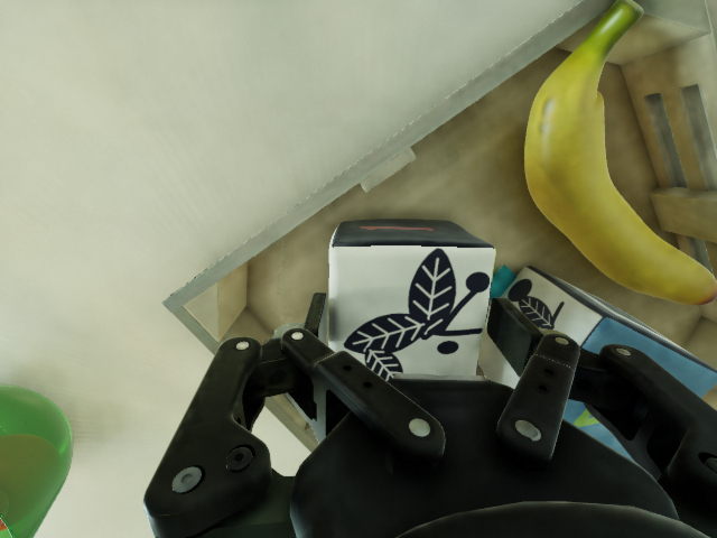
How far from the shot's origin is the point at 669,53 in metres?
0.148

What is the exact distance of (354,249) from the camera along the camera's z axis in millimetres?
134

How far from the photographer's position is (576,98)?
0.138 meters

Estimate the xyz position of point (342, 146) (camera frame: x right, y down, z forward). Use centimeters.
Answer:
(-1.1, -8.0, 19.6)

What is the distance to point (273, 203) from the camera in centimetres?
20.9

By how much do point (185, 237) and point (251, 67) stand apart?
12.1 centimetres

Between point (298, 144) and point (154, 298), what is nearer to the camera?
point (298, 144)

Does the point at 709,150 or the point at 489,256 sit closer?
the point at 489,256

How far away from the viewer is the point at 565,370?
0.303 feet

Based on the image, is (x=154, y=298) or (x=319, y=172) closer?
(x=319, y=172)

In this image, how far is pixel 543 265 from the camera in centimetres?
21.7

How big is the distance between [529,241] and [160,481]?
228 millimetres

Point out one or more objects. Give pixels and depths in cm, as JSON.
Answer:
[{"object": "yellow banana toy", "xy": [555, 148], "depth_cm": 15.3}]

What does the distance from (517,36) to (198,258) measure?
0.250m

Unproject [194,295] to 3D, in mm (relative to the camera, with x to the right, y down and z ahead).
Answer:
(-95, 15, 174)

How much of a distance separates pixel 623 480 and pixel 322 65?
0.219 meters

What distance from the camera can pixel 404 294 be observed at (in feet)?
0.459

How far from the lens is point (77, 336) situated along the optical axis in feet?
0.813
